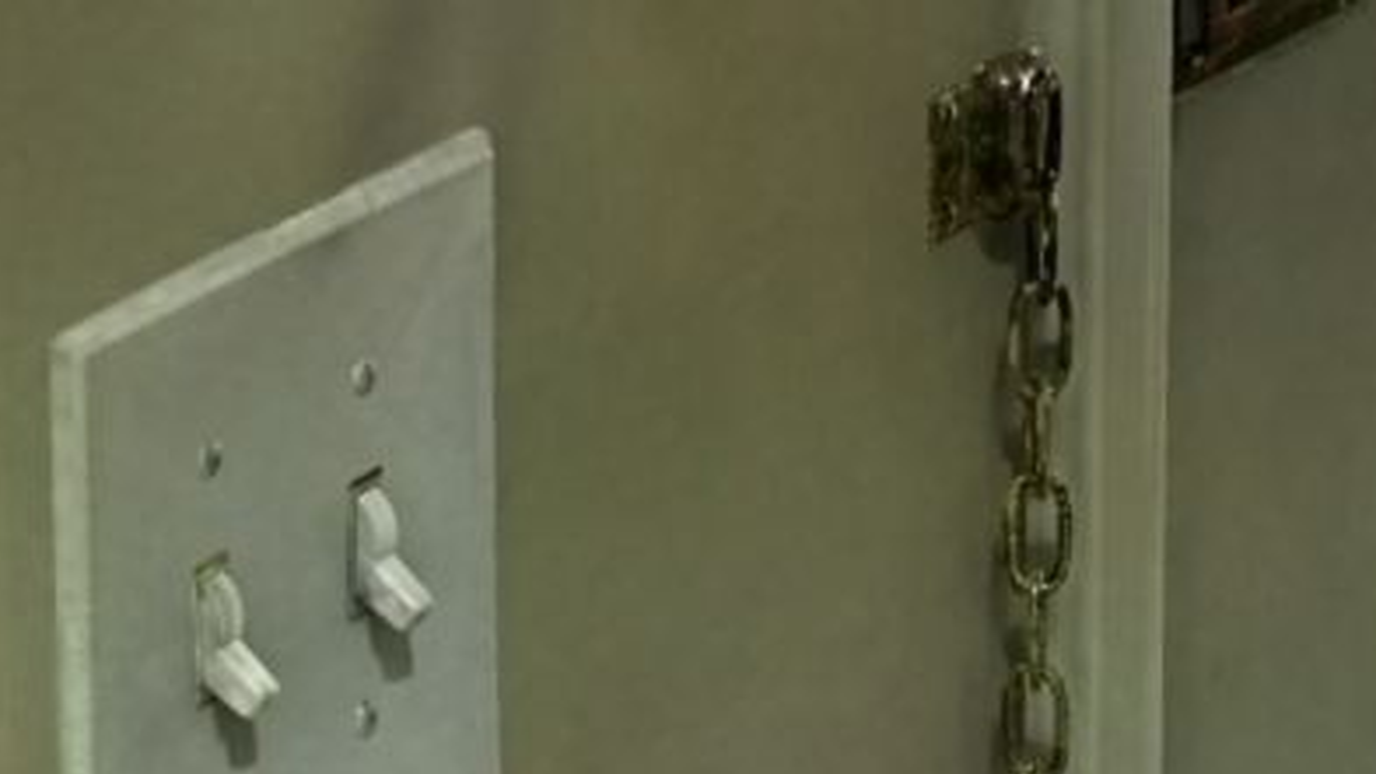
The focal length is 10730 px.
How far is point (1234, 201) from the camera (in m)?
2.06
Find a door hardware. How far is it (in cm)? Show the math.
Location: (982, 113)
Endpoints: (994, 56), (994, 223)
Apparent size = 223 - 56 = 167 px
Real size ≈ 3.1 cm
Distance from the camera = focal length × real size / apparent size = 10730 × 3.1 / 167 = 199.2 cm
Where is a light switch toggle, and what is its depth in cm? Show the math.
Location: (239, 663)
Endpoints: (203, 599), (255, 717)
Apparent size = √((255 - 203)² + (717 - 599)²) = 129 px
Real size ≈ 2.1 cm
Distance from the camera = focal length × real size / apparent size = 10730 × 2.1 / 129 = 174.7 cm
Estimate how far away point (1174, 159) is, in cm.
203.0
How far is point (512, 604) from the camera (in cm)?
184.7
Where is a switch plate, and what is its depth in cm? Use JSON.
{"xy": [278, 327], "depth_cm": 175.5}
